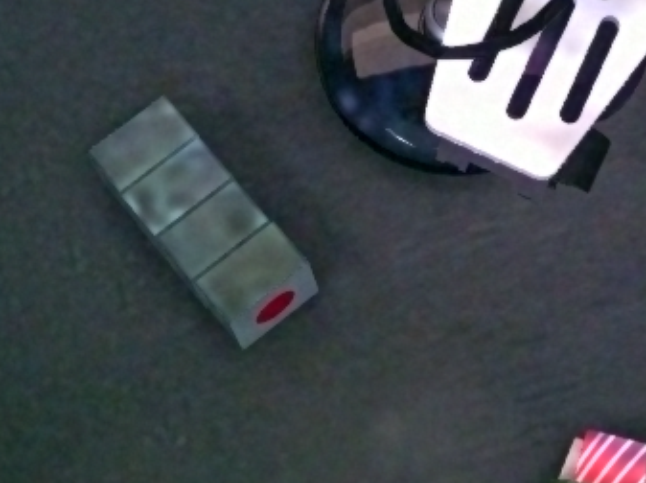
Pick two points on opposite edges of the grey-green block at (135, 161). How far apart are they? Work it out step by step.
Physical size ≈ 3.9 cm
Endpoints: (106, 185), (185, 120)
Size in pixels = √((185 − 106)² + (185 − 120)²) = 102 px
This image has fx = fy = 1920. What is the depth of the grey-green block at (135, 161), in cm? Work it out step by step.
Depth = focal length × physical size ÷ size in pixels = 1920 × 3.9 ÷ 102 = 73.4 cm
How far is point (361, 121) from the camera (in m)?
0.765
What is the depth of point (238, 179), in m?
0.767
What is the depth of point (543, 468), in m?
0.731
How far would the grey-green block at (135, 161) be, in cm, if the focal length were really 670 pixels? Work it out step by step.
Depth = focal length × physical size ÷ size in pixels = 670 × 3.9 ÷ 102 = 25.6 cm
